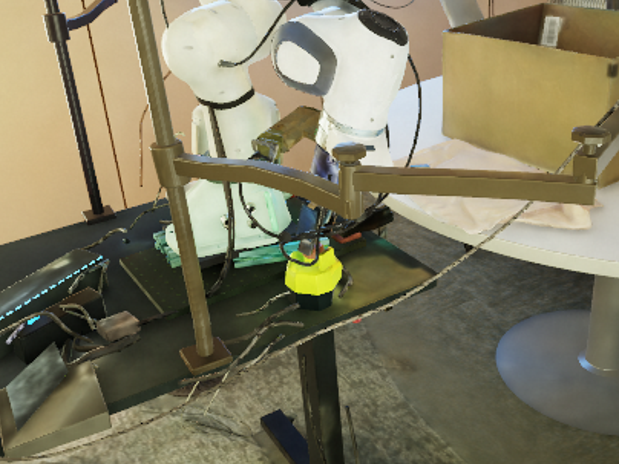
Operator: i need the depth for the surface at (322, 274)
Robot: 106.4 cm
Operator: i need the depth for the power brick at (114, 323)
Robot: 106.2 cm
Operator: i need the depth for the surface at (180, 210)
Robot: 88.8 cm
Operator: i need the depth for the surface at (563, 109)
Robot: 145.2 cm
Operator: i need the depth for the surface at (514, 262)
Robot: 260.5 cm
